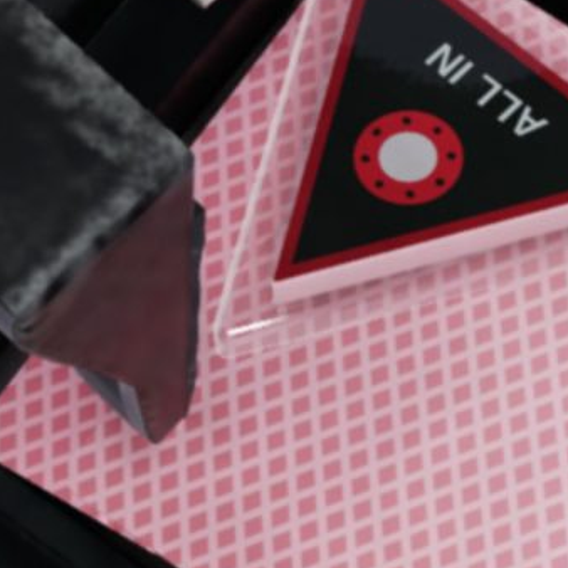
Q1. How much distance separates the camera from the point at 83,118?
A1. 266mm

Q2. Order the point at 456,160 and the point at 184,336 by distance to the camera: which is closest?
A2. the point at 184,336

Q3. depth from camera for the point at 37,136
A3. 265mm

